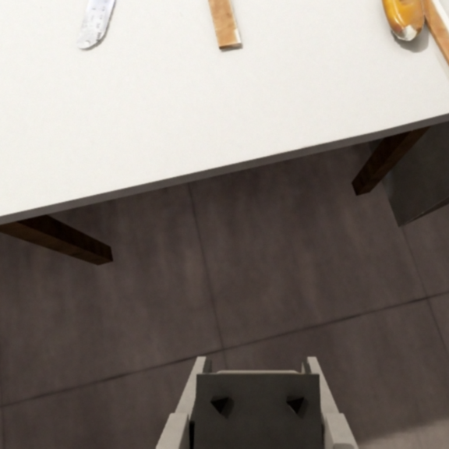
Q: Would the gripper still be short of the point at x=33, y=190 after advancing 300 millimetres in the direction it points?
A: No.
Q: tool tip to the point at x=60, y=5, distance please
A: 390 millimetres.
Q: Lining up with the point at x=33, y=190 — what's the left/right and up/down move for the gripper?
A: Left 190 millimetres, up 78 millimetres.
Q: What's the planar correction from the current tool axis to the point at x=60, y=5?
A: Left 193 millimetres, up 254 millimetres.
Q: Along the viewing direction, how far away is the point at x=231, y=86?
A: 334 millimetres.
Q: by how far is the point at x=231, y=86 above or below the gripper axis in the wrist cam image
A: Up 171 millimetres.
